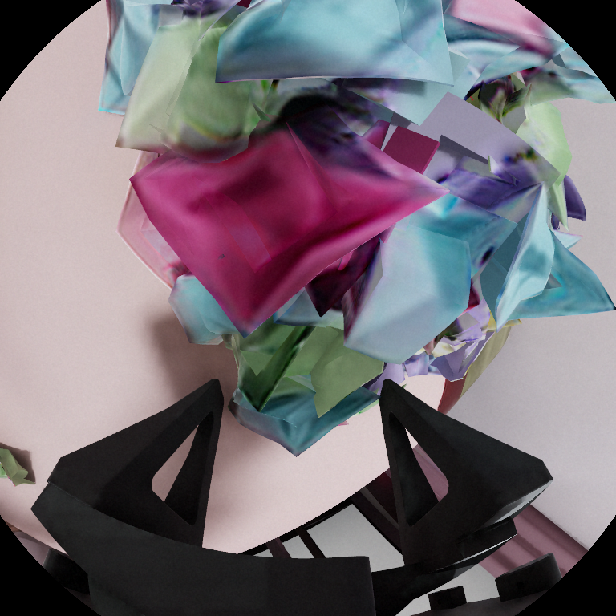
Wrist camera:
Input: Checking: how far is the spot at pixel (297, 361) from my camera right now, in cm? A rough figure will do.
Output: Approximately 10 cm
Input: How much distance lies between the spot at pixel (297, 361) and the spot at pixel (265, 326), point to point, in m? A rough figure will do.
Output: Approximately 0.02 m
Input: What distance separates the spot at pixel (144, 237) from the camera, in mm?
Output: Approximately 69 mm
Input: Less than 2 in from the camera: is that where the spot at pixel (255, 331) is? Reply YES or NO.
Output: NO
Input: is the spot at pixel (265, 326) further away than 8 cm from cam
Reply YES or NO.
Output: YES
